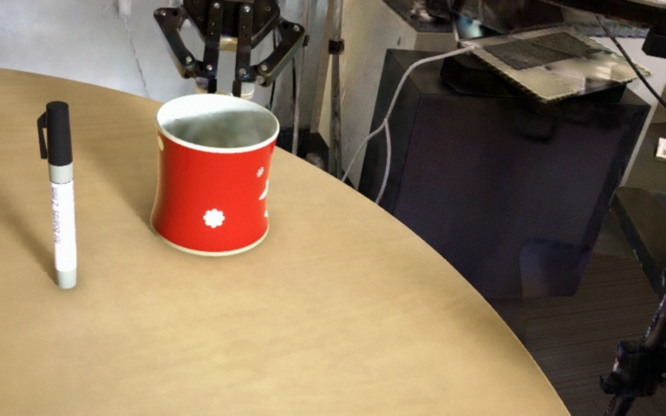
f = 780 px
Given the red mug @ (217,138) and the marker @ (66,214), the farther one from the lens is the red mug.
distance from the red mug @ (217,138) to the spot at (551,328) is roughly 1.32 metres
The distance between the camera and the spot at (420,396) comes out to 0.50 metres.
